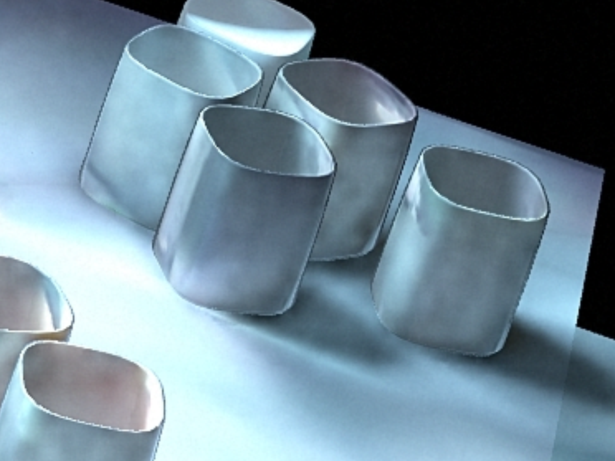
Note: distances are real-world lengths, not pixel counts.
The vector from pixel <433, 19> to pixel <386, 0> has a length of 0.04 meters.
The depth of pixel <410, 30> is 3.63 meters.
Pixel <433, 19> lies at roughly 3.62 meters from the camera.
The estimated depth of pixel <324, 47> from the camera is 3.65 meters.
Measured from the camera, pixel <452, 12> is 3.62 meters away.
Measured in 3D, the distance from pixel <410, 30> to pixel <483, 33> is 0.06 meters.
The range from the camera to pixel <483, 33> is 3.62 meters.
